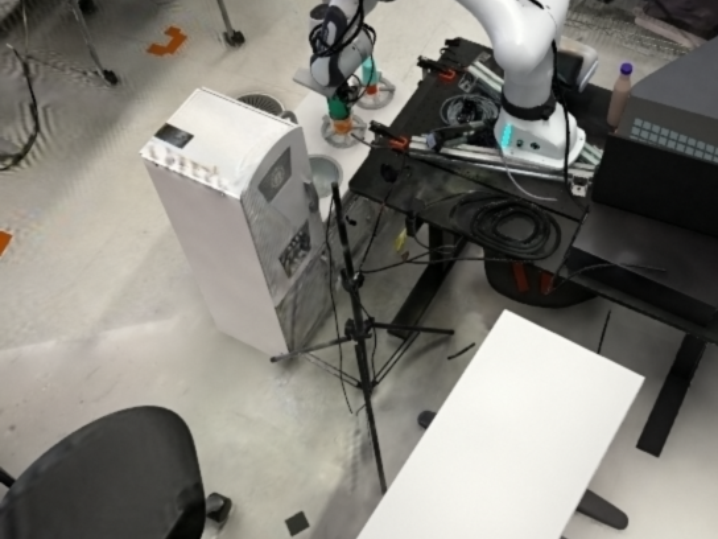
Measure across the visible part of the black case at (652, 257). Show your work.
Physical span ≈ 18.3 cm
Endpoints: (635, 298), (667, 223)
Apparent span = √((667 - 635)² + (298 - 223)²) = 82 px
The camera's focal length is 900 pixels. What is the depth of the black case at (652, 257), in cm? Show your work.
Depth = focal length · physical span / apparent span = 900 · 18.3 / 82 = 200.9 cm
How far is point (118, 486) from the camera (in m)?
2.094
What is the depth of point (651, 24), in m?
3.270
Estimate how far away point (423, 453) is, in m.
1.779
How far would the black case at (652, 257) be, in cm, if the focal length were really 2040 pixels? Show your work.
Depth = focal length · physical span / apparent span = 2040 · 18.3 / 82 = 455.3 cm
